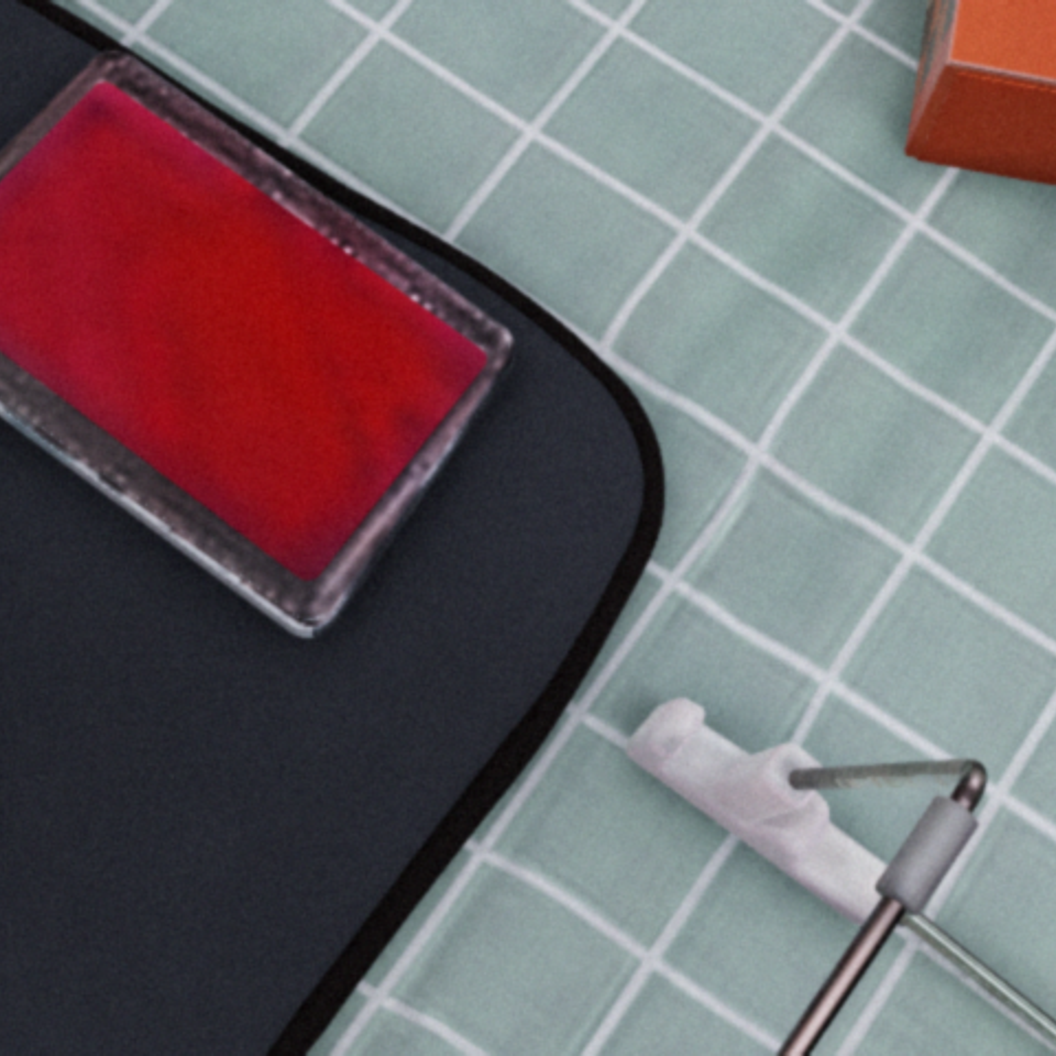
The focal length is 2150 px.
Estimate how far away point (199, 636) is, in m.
0.48
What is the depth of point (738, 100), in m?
0.55
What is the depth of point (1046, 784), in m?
0.50
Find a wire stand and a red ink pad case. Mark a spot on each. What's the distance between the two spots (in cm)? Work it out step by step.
Wire stand: pixel (716, 773), depth ≈ 47.7 cm
Red ink pad case: pixel (262, 353), depth ≈ 49.3 cm
Difference across the image ≈ 14.1 cm
Depth difference = 49.3 - 47.7 = 1.6 cm
Straight-line distance = sqrt(difference across the image^2 + depth difference^2) = sqrt(14.1^2 + 1.6^2) = 14.2 cm
